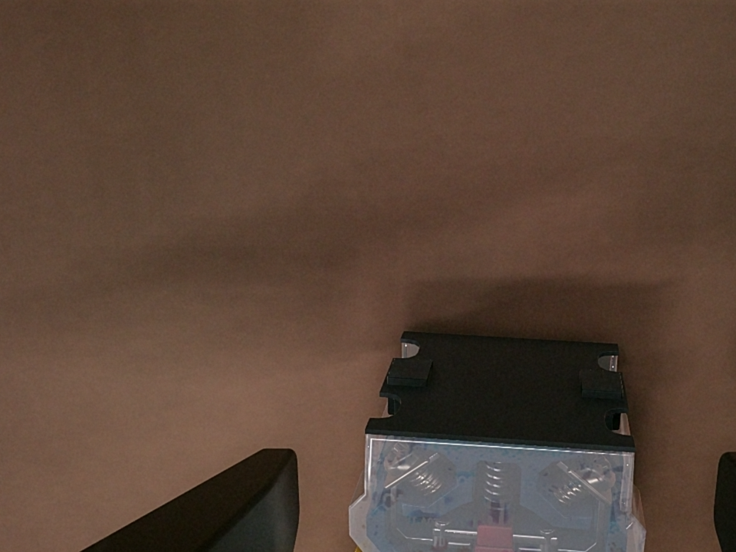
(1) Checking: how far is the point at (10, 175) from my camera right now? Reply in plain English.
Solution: That's 12.6cm.
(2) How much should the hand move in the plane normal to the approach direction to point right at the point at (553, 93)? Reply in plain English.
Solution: Move the gripper 0.6cm to the right and 4.8cm up.
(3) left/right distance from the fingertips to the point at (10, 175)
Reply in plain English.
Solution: For the point at (10, 175): 7.3cm to the left.
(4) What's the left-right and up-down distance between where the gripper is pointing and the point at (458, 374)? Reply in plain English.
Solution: Move 0.6cm to the left and 1.1cm up.
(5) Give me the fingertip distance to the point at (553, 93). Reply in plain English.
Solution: The fingertips are 5.2cm from the point at (553, 93).
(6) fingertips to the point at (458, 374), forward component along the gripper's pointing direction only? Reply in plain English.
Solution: 1.2cm along the approach axis.
